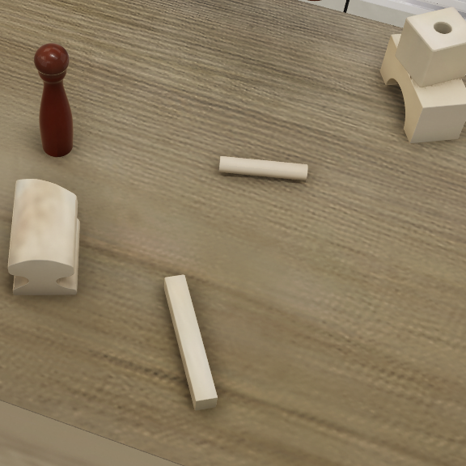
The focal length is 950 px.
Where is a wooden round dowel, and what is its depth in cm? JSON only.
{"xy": [258, 165], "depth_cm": 51.8}
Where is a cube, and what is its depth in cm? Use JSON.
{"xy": [440, 56], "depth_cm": 51.1}
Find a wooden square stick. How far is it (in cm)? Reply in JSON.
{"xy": [195, 361], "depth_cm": 44.2}
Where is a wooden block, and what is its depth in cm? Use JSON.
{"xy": [446, 113], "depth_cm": 52.6}
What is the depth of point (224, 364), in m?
0.453
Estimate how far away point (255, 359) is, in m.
0.455
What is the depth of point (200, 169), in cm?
52.6
